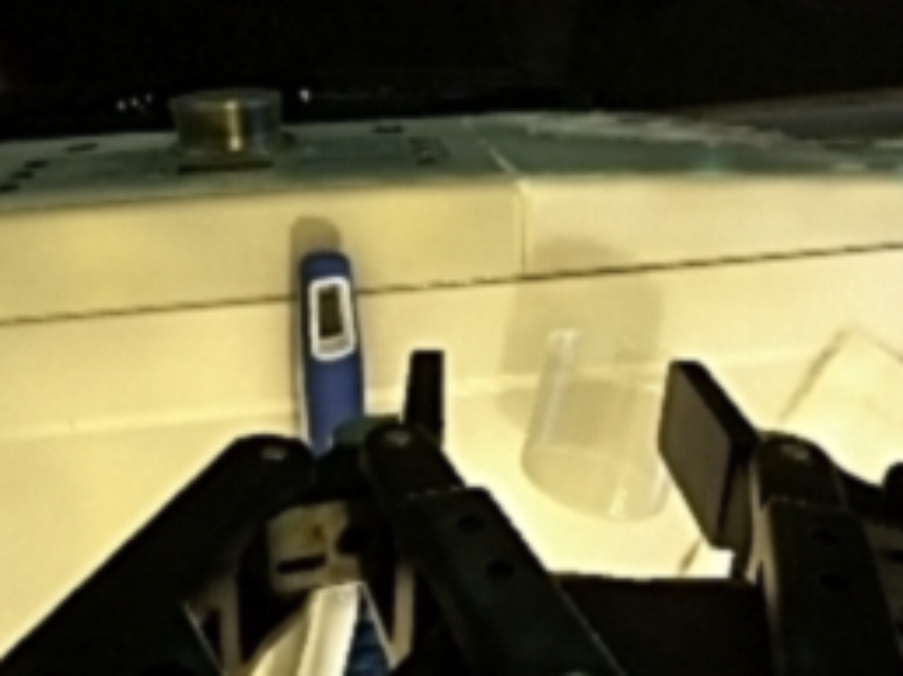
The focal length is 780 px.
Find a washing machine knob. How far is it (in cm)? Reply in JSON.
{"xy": [225, 127], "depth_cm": 35.3}
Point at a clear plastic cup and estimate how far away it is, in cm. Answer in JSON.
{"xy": [575, 404], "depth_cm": 29.3}
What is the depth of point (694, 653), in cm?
8.5
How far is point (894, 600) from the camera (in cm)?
11.8
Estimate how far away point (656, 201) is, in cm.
33.4
